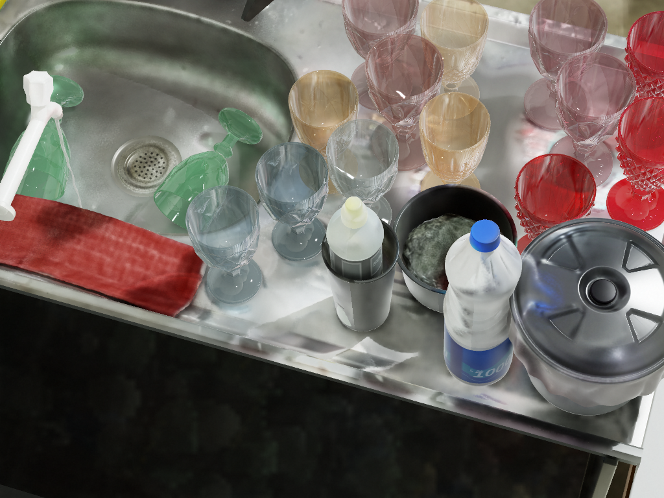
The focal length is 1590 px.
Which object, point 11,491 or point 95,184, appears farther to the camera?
point 11,491

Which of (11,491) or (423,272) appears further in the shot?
(11,491)

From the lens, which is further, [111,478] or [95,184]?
[111,478]

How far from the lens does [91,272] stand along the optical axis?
1.854 m

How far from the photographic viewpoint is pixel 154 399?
8.866 ft

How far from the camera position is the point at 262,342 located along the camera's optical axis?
5.871 feet

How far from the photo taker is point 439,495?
8.548 ft

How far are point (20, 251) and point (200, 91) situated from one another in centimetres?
38.0

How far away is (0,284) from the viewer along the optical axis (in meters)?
1.794

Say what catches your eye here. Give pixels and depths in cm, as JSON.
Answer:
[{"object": "white bottle", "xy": [478, 281], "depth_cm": 159.5}, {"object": "white tap knob", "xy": [40, 94], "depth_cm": 166.1}, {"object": "blue goblet", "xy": [209, 226], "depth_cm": 177.6}]

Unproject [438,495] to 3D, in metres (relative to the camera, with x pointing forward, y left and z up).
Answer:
(2.605, -0.174, -0.405)

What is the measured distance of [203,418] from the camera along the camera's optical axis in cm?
268.3

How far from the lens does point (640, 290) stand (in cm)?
161.9

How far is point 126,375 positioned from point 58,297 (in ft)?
3.135

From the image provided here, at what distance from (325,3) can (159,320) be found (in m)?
0.506

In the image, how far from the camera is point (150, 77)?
213.2 centimetres

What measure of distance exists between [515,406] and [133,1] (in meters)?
0.731

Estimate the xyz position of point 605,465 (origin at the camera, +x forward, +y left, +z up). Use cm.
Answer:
(175.0, -30.2, -23.8)
